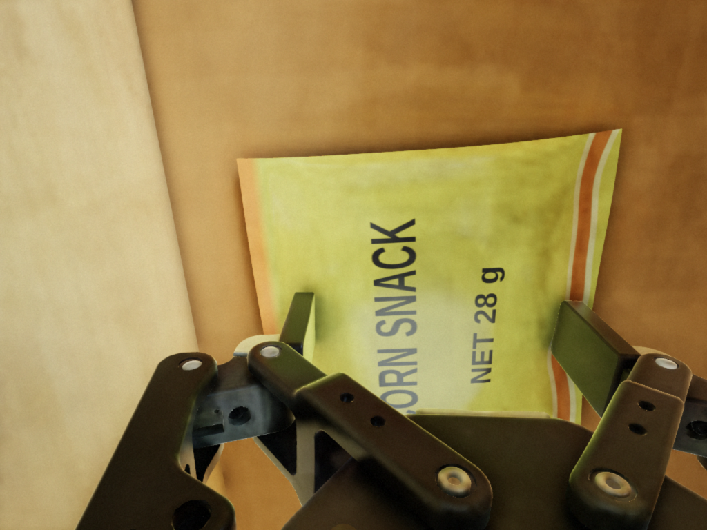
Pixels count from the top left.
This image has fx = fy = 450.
<question>Figure out the depth difference between the surface at x=499, y=30 and the closer surface at x=5, y=316
Report lengths in mm.</question>
<answer>Approximately 51 millimeters</answer>
<question>What's the z-distance of the surface at x=39, y=236 from the camera? Report lengths in mm.</question>
<answer>Approximately 96 millimeters</answer>
<question>Between the surface at x=39, y=236 and the surface at x=499, y=30, how far is it? Report lengths in mm.</question>
<answer>Approximately 136 millimeters</answer>
<question>distance between the surface at x=492, y=138 and the surface at x=373, y=106? Report lengths in mm.</question>
<answer>Approximately 41 millimeters</answer>
